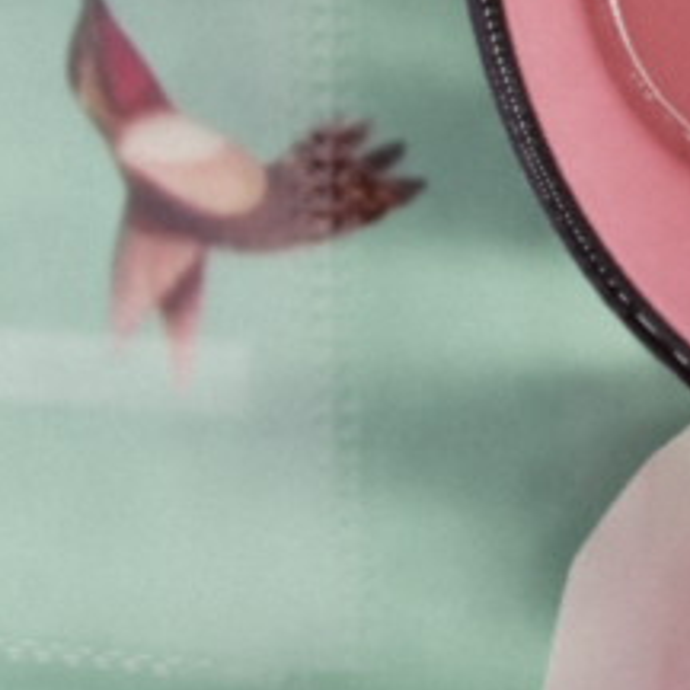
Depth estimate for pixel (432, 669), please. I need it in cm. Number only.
22.6
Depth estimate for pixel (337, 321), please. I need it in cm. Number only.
21.1
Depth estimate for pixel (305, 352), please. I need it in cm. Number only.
21.4
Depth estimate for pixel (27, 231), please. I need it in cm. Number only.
21.8
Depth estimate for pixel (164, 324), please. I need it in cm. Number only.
21.7
